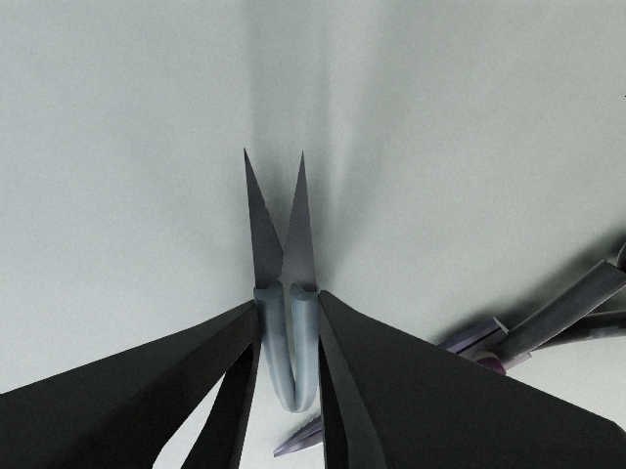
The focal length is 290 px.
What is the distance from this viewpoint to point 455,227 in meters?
0.088

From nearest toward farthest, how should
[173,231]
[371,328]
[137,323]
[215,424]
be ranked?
[371,328], [215,424], [173,231], [137,323]

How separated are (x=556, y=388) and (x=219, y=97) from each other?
0.615 ft

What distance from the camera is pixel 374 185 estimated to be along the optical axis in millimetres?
81

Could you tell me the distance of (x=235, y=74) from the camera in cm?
6.6

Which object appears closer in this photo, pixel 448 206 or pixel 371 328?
pixel 371 328

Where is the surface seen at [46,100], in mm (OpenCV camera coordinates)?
(-65, -33, 69)

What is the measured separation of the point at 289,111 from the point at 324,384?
0.069 meters

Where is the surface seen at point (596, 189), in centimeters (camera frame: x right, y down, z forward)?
(8.0, -1.3, 8.1)

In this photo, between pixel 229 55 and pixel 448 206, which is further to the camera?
pixel 448 206

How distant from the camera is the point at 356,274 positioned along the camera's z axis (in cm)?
9.8

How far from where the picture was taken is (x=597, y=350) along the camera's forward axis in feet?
0.395

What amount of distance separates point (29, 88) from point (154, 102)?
29 millimetres

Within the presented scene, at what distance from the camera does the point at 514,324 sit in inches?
4.41

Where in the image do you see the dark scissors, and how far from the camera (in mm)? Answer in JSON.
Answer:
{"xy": [545, 326], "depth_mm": 96}

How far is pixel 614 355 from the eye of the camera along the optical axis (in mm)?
122

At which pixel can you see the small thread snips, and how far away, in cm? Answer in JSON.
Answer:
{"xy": [298, 252], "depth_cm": 7.6}

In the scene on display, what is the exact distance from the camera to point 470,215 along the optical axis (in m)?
0.086

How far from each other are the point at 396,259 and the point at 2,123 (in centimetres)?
11.5
